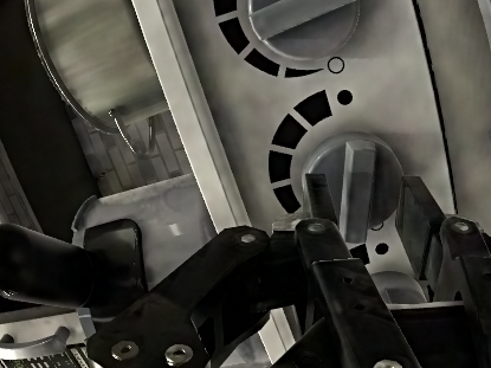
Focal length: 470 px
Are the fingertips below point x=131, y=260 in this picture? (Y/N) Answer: N
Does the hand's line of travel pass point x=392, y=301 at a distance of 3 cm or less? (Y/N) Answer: N
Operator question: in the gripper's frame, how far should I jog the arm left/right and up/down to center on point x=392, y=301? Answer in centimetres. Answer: right 2.1 cm, down 5.5 cm
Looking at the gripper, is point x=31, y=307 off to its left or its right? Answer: left
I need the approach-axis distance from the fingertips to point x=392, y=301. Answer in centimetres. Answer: 0.7 cm
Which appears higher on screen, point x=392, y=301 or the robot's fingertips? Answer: the robot's fingertips
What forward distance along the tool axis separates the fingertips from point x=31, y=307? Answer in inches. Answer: 6.4 in
